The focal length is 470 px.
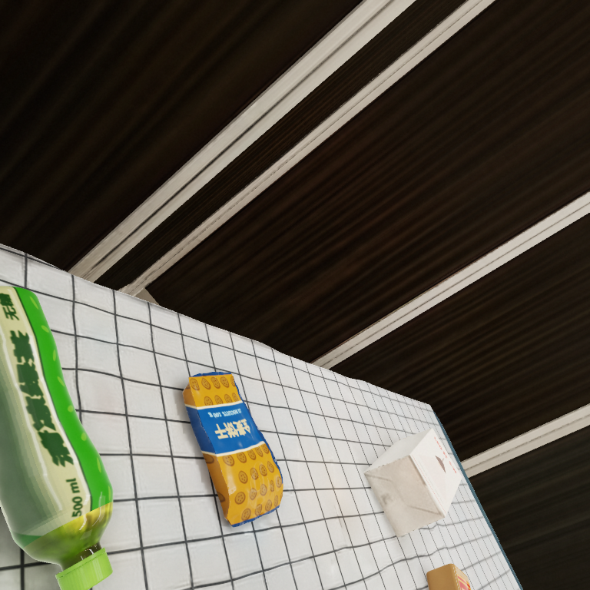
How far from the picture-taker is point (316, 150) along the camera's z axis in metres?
1.21

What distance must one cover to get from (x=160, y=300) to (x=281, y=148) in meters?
0.64

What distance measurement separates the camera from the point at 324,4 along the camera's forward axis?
1.978 ft

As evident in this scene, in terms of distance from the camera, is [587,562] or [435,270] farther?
[587,562]

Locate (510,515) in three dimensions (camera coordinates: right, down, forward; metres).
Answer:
(0.647, 0.661, 1.421)

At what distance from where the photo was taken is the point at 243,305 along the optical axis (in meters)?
1.39

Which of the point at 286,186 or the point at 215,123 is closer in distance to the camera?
the point at 215,123

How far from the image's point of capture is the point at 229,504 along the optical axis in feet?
1.51

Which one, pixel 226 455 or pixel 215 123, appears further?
pixel 215 123

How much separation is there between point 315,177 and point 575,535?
1.27m

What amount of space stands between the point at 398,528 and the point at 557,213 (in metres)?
0.81

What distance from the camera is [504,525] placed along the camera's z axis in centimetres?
143.1

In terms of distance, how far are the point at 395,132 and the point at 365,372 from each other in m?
0.66

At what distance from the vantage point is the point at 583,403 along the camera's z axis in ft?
4.26

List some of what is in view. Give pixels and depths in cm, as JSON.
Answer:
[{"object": "white lamp box", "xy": [421, 498], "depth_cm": 71.3}]

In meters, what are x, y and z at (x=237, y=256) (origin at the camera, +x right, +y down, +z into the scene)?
(-0.163, -0.108, 1.346)

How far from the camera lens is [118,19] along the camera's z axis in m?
0.57

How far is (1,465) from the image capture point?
0.30m
